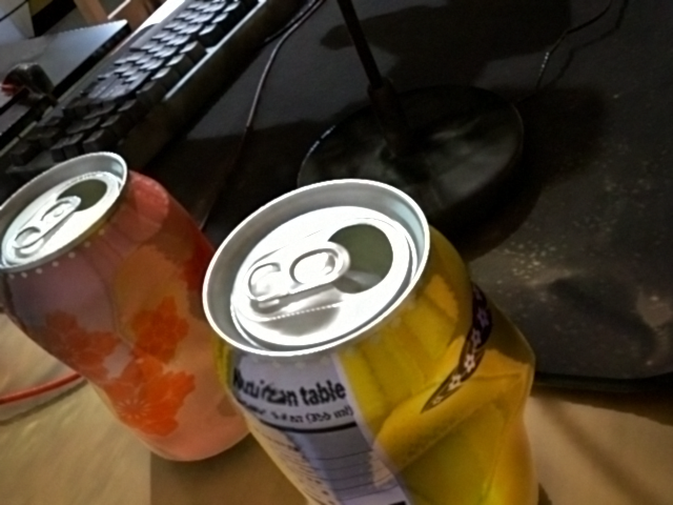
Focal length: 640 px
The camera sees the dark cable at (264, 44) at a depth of 557 millimetres.
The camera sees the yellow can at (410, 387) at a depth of 132 millimetres.
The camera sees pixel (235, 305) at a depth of 148 millimetres.
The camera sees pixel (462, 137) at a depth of 326 millimetres.
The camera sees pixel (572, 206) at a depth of 291 millimetres.
